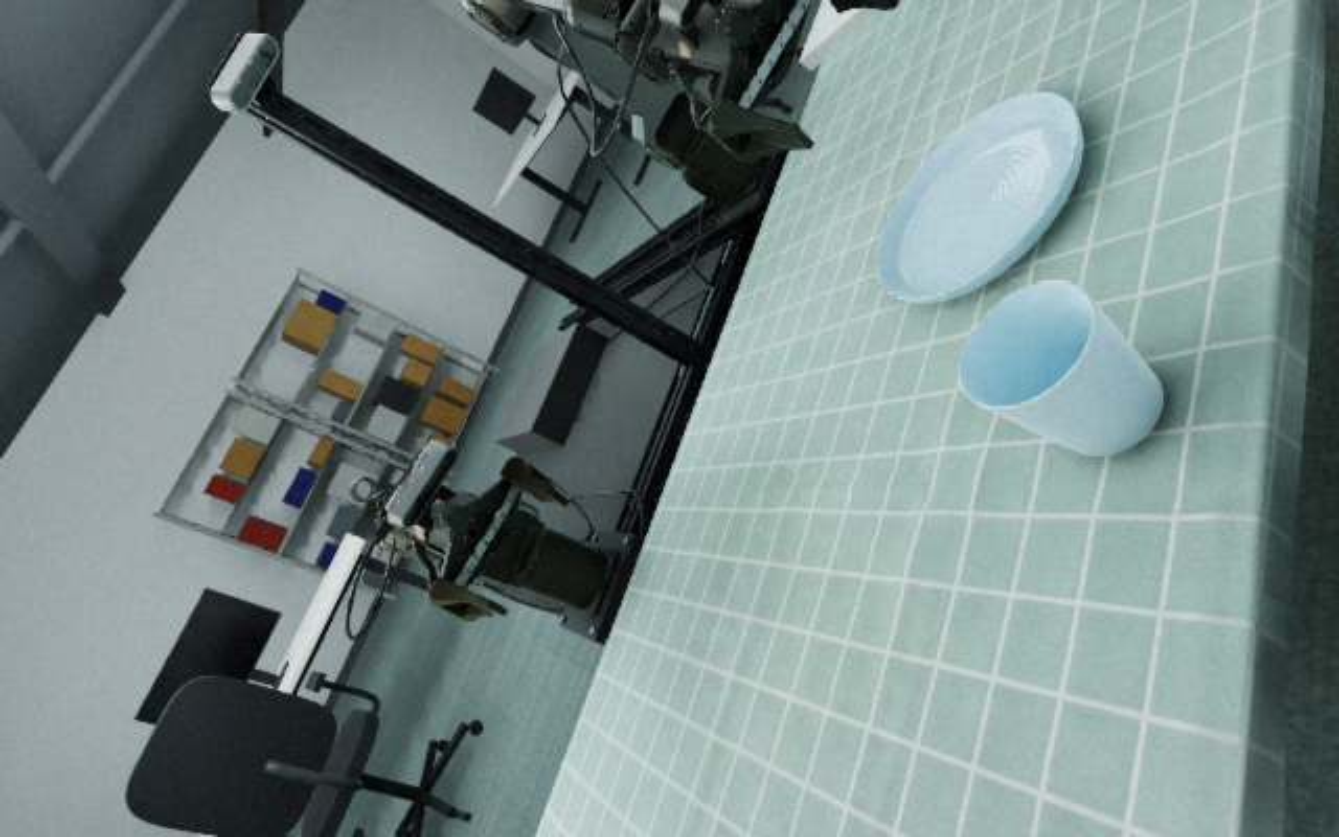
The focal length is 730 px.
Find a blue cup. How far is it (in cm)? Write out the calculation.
Location: (1091, 390)
Opposite edges: (991, 309), (1129, 447)
Size in pixels = √((1129 - 991)² + (447 - 309)²) = 195 px
Actual size ≈ 10.0 cm
Depth = focal length × actual size / size in pixels = 730 × 10.0 / 195 = 37.4 cm
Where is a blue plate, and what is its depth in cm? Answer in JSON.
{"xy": [988, 195], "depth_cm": 57.4}
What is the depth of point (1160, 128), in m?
0.467
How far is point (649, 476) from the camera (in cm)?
96.6
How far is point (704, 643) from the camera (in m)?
0.633
